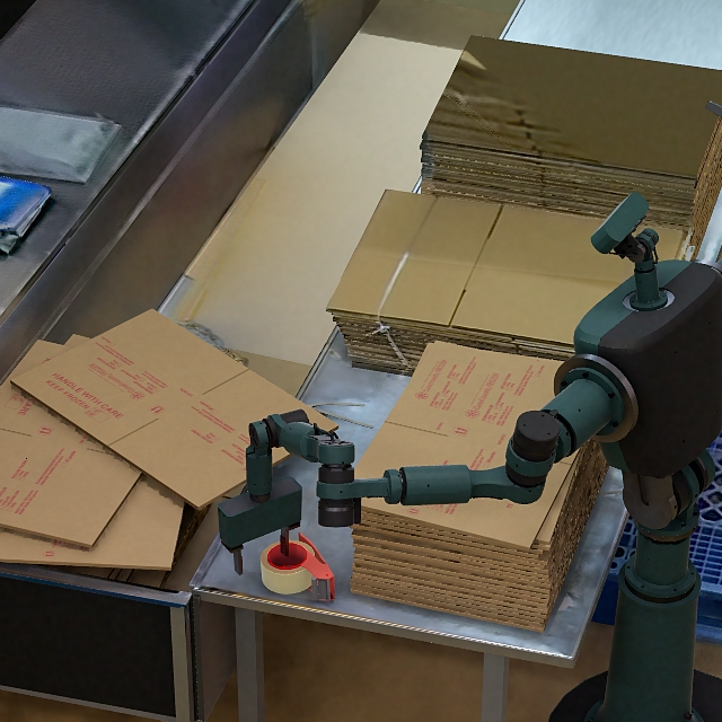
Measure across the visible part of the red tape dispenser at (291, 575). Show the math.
Real size ≈ 11.9 cm
Opposite edges: (265, 586), (325, 562)
Apparent size = √((325 - 265)² + (586 - 562)²) = 65 px
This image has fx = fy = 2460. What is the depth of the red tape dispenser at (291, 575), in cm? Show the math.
Depth = focal length × real size / apparent size = 2460 × 11.9 / 65 = 450.4 cm
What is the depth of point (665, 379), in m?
4.301
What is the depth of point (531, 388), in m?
4.709
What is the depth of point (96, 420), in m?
4.743
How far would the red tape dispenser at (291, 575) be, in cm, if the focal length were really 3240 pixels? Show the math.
Depth = focal length × real size / apparent size = 3240 × 11.9 / 65 = 593.2 cm
